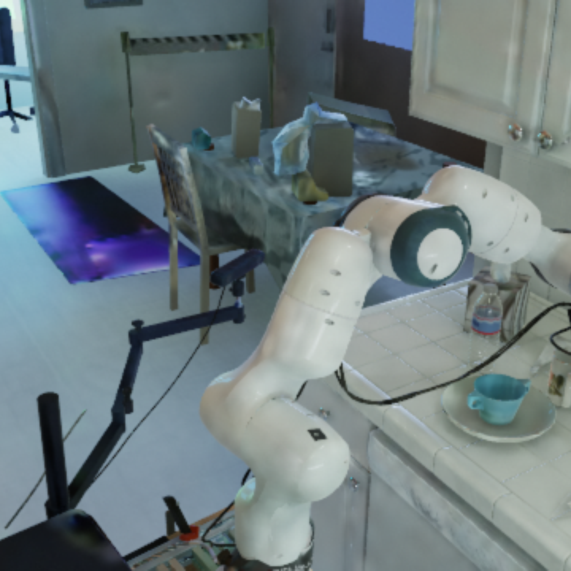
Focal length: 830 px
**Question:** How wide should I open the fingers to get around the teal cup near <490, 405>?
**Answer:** 0.09 m.

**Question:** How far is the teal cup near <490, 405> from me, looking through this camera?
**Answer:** 1.58 m.

